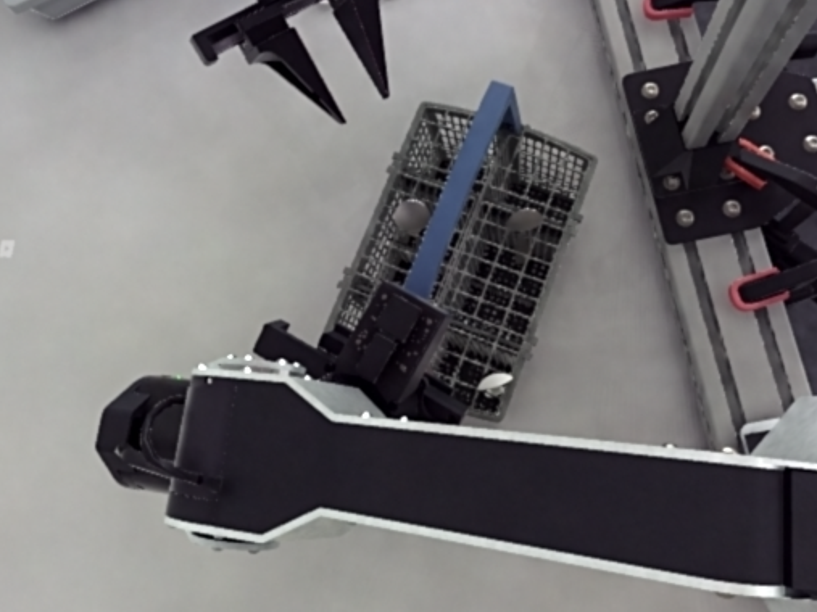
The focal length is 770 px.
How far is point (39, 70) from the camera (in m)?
0.812
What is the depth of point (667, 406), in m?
0.656
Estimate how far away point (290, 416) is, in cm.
28.4
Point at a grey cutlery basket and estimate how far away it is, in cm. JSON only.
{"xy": [452, 205], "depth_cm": 49.3}
